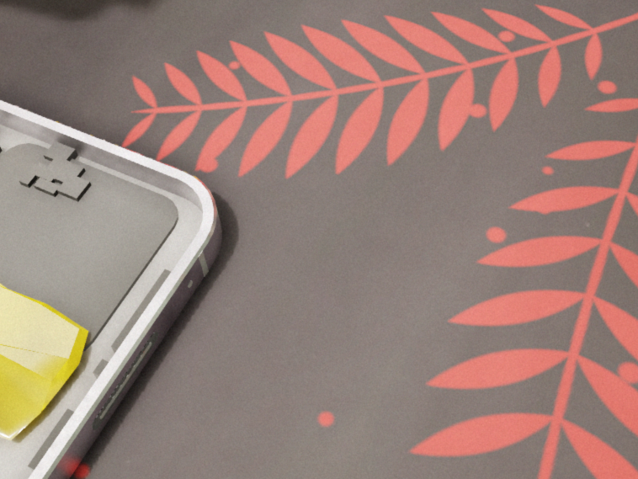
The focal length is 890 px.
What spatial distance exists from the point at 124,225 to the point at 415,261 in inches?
2.09

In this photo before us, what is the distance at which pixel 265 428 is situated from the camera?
142 mm

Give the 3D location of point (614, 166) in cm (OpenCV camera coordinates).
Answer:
(5.5, -1.4, 16.7)

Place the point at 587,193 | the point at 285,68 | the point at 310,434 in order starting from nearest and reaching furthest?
the point at 310,434 → the point at 587,193 → the point at 285,68

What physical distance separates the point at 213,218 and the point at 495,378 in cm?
5.5

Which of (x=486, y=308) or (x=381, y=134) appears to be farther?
(x=381, y=134)

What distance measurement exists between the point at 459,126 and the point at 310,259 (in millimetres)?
41

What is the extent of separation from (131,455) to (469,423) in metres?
0.054

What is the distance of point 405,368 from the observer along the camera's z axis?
0.480 feet

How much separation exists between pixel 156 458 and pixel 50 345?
26 mm

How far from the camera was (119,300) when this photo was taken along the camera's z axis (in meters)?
0.153

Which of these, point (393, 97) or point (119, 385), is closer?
point (119, 385)

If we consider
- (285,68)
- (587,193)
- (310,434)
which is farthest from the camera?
(285,68)

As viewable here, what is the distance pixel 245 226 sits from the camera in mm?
164

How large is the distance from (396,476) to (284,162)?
65 mm

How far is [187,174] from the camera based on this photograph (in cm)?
16.2

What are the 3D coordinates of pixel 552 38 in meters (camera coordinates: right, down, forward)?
(0.048, -0.042, 0.187)

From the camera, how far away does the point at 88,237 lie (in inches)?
6.34

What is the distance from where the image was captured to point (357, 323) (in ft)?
0.497

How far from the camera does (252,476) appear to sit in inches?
5.41

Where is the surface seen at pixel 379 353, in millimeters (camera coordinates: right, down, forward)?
(10, 19, 148)

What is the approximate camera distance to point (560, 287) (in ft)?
0.503

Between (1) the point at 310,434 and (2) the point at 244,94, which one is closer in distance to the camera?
(1) the point at 310,434
